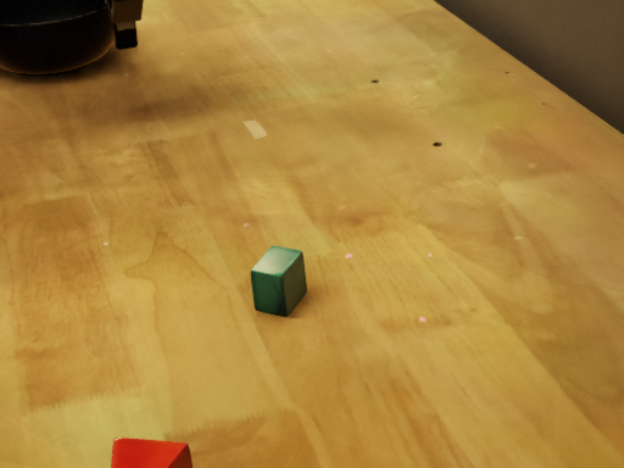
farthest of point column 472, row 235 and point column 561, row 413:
point column 472, row 235
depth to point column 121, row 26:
1.003 m
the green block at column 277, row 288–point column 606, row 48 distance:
0.453 m
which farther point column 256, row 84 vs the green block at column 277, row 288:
point column 256, row 84
